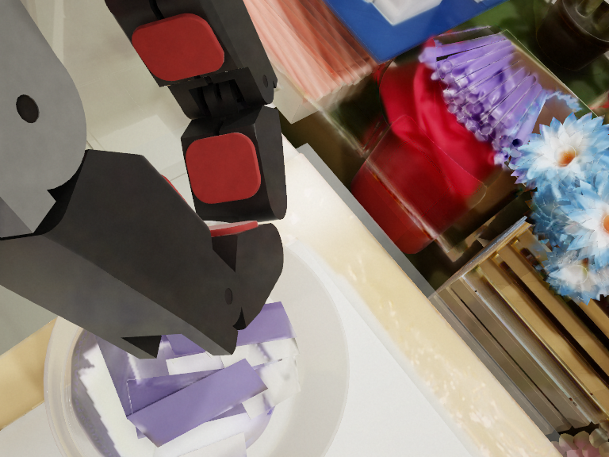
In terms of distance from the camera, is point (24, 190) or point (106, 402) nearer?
point (24, 190)

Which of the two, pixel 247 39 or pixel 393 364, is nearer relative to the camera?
pixel 247 39

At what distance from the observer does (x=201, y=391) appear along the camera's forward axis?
0.258m

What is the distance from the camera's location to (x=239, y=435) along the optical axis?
0.258m

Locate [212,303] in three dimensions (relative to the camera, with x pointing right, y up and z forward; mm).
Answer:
(-31, -25, 174)

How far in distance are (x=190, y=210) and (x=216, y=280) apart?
0.086 ft

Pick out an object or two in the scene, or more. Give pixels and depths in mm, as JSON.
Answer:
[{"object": "purple strip", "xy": [228, 391], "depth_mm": 262}]

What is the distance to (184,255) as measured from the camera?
16.1cm

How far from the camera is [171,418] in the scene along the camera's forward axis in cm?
25.1

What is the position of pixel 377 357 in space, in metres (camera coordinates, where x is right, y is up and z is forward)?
(0.055, -0.097, 0.393)

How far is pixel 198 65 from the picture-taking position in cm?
21.7

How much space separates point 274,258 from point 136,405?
99 millimetres

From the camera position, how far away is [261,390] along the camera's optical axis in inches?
10.48

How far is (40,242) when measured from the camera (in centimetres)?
11.9

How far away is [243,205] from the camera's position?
240 mm

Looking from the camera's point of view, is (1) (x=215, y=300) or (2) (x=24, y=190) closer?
(2) (x=24, y=190)

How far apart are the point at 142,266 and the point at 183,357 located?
0.451 ft

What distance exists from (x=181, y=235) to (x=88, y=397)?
133 mm
